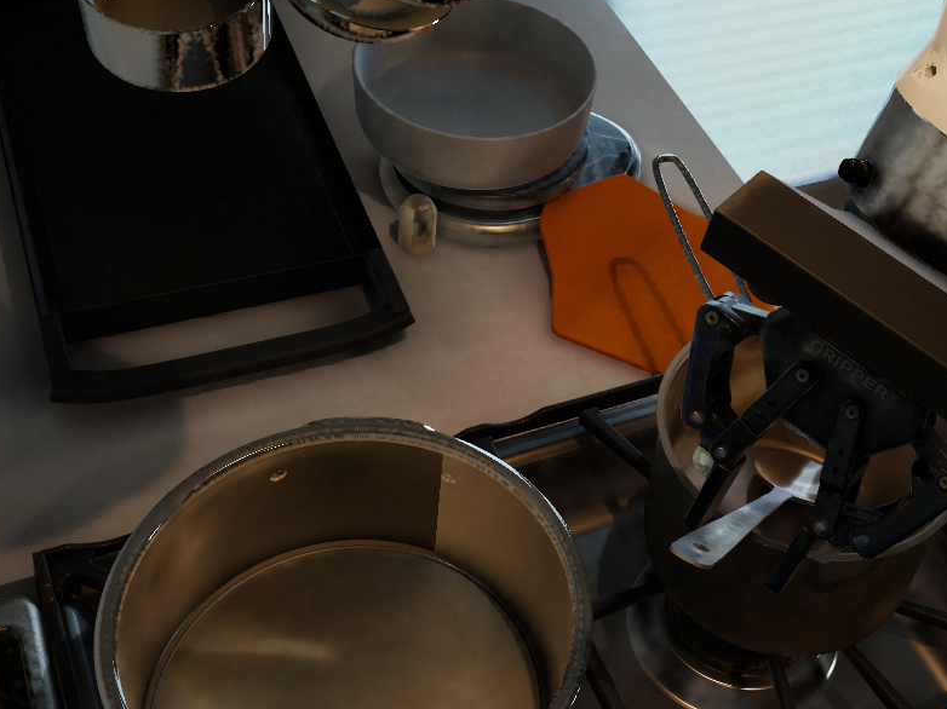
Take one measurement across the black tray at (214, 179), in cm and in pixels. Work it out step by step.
True span ≈ 22.3 cm
Opposite edges: (7, 177), (320, 111)
Apparent span = √((320 − 7)² + (177 − 111)²) = 320 px
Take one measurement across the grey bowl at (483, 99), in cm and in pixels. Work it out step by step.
True span ≈ 17.9 cm
Opposite edges: (369, 140), (592, 54)
Apparent span = √((592 − 369)² + (140 − 54)²) = 239 px
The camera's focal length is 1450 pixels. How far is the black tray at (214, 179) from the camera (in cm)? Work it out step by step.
Distance from the camera = focal length × true span ÷ apparent span = 1450 × 22.3 ÷ 320 = 101.0 cm
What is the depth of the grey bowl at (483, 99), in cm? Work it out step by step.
Distance from the camera = focal length × true span ÷ apparent span = 1450 × 17.9 ÷ 239 = 108.6 cm
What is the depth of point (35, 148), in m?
1.035
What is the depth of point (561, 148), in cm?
102.7
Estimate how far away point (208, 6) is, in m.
0.580
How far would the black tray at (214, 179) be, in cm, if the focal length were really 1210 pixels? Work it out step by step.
Distance from the camera = focal length × true span ÷ apparent span = 1210 × 22.3 ÷ 320 = 84.3 cm
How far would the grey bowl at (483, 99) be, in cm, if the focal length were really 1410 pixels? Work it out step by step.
Distance from the camera = focal length × true span ÷ apparent span = 1410 × 17.9 ÷ 239 = 105.6 cm
